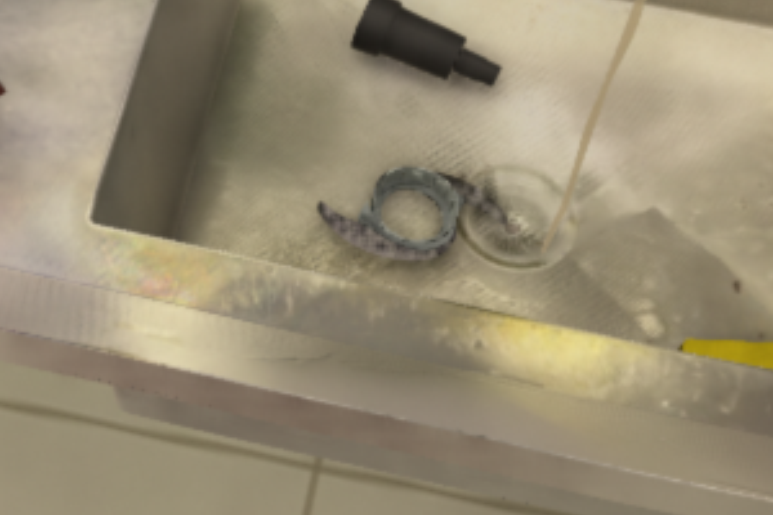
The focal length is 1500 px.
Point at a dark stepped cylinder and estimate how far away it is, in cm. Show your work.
Location: (395, 27)
Endpoints: (360, 17), (494, 84)
Apparent span = √((494 - 360)² + (84 - 17)²) = 150 px
Real span ≈ 11.3 cm
Depth = focal length × real span / apparent span = 1500 × 11.3 / 150 = 113.0 cm
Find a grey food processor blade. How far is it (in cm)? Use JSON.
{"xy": [459, 191], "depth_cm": 110.7}
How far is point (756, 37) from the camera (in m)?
1.17
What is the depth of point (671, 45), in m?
1.17
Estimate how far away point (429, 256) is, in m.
1.07
